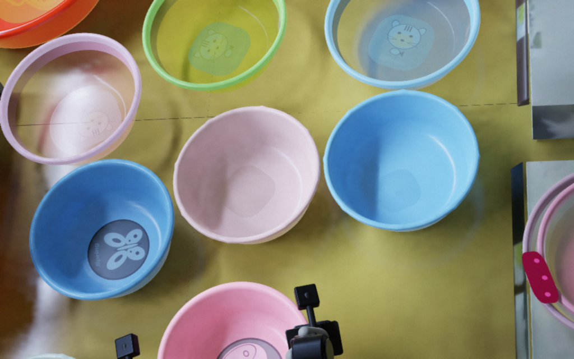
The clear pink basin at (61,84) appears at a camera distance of 9.1 ft.
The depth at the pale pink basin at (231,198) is 8.3 ft.
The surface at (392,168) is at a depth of 8.1 ft.
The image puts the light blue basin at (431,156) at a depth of 8.1 ft.
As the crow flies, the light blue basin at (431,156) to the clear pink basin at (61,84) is 3.3 ft.
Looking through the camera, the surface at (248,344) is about 7.3 ft away.
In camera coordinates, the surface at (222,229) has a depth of 8.2 ft.
